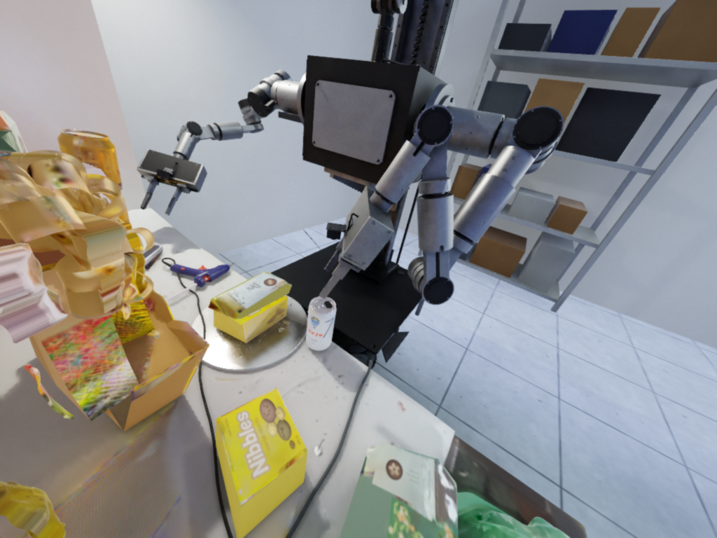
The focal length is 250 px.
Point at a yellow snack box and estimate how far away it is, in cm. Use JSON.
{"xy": [274, 460], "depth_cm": 33.1}
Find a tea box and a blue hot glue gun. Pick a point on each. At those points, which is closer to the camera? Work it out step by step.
Tea box: pixel (266, 287), depth ≈ 55.8 cm
Blue hot glue gun: pixel (204, 275), depth ≈ 67.7 cm
Compare the depths: 55.8 < 67.7
Closer to the camera: tea box
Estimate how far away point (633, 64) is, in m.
1.181
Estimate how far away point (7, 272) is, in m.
0.152
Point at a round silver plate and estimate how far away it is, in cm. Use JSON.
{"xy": [224, 352], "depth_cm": 51.5}
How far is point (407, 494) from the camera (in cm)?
32.2
